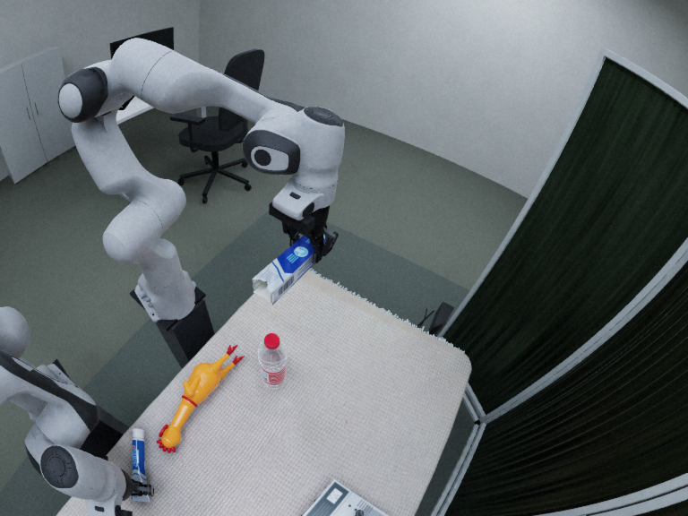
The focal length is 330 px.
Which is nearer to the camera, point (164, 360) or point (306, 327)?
point (306, 327)

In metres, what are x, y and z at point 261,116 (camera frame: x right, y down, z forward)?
(-0.166, -0.284, 0.598)

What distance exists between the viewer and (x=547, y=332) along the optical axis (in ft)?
3.467

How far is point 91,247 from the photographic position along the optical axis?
6.042ft

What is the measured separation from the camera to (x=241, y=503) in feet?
1.891

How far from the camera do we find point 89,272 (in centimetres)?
170.3

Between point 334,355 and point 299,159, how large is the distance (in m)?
0.573

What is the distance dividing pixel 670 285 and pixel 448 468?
1.265 metres

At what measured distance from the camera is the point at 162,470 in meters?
0.584

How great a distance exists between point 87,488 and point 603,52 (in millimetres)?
1565

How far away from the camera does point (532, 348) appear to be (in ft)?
3.710

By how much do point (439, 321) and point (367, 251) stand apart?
2.387 feet

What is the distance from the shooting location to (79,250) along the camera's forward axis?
70.91 inches

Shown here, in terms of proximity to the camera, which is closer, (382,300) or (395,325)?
(395,325)

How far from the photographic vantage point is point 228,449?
0.664 meters

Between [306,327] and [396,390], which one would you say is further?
[306,327]

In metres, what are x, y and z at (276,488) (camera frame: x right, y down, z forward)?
(-0.157, 0.537, 0.619)

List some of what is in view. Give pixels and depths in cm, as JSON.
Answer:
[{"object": "toothpaste tube", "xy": [138, 474], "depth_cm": 53.9}, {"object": "blue white box", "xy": [297, 257], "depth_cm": 71.0}, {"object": "clear plastic bottle", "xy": [274, 358], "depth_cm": 67.8}, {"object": "orange rubber chicken", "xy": [211, 375], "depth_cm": 72.4}]
